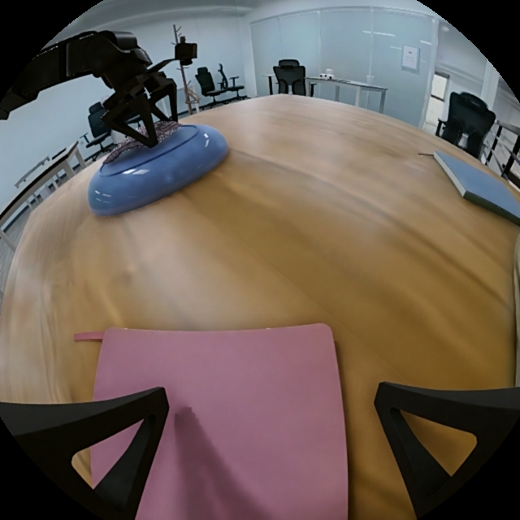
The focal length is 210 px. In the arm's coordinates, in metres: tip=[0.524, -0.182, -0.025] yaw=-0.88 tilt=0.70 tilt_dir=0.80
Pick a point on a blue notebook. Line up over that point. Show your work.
Blue notebook: at (465, 175)
Going straight down, the gripper lands at: (275, 405)
Gap right in the image ≈ 0.329 m
Gap up in the image ≈ 0.238 m
Image right, in the arm's axes = (cos(yaw), sin(yaw)) = (cos(-0.88), sin(-0.88)) = (0.637, -0.771)
Image up, in the arm's axes = (-sin(yaw), cos(yaw)) = (0.771, 0.637)
Move = gap right * image right + gap up * image up = 0.329 * (0.637, -0.771) + 0.238 * (0.771, 0.637) = (0.393, -0.102) m
Target = tip + move = (0.524, -0.182) + (0.393, -0.102) = (0.917, -0.284) m
Length of the move = sqrt(0.393^2 + (-0.102)^2) = 0.406 m
Lined up to begin with (within 0.02 m)? 0.406 >= 0.02, so no
